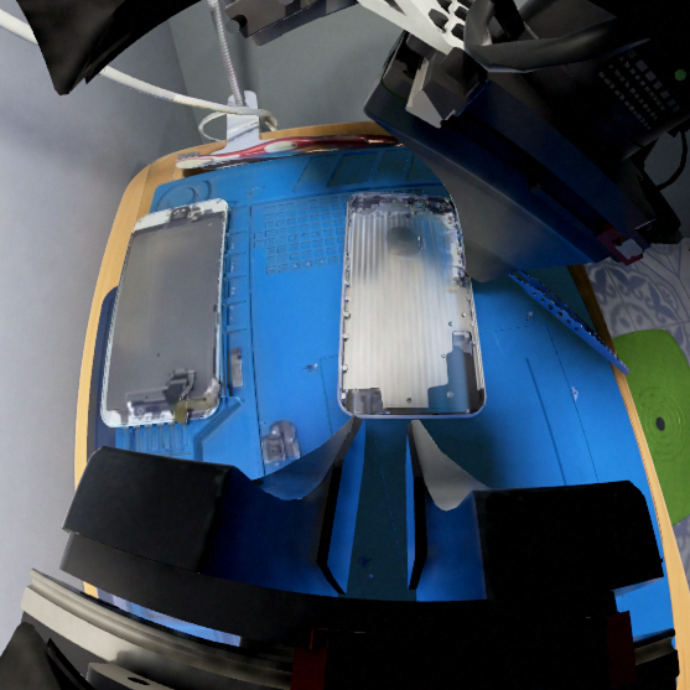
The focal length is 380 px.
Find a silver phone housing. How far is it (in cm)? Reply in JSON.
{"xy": [389, 328], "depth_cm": 20.9}
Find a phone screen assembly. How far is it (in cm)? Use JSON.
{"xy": [180, 363], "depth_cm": 17.8}
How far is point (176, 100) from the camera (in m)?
0.160
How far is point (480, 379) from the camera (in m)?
0.197
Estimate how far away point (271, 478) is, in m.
0.079
